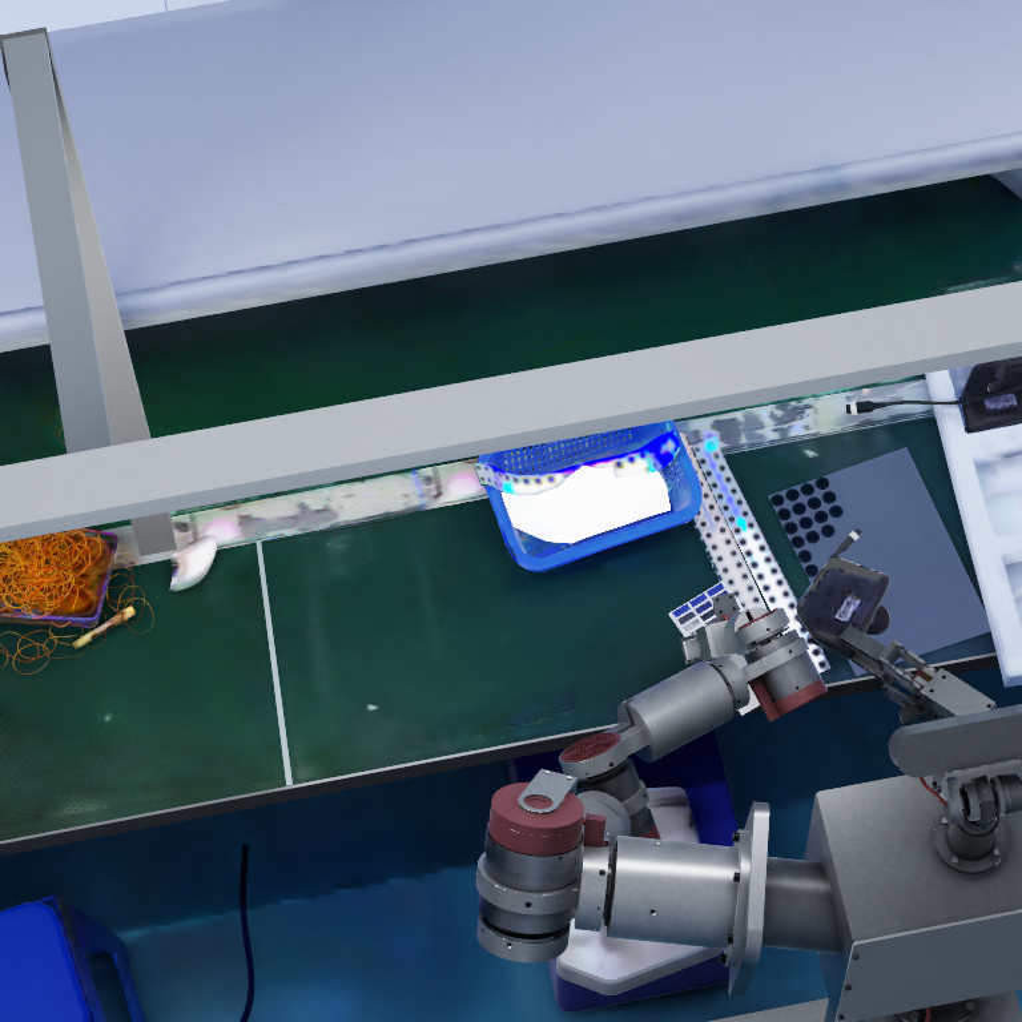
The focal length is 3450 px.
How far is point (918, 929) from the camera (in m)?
3.353
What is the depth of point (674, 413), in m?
3.104
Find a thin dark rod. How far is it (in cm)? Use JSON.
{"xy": [241, 904], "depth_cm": 467.3}
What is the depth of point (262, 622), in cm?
425.8
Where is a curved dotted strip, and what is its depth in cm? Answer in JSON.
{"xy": [660, 451], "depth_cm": 427.3}
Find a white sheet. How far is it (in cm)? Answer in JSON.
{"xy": [619, 503], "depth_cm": 430.2}
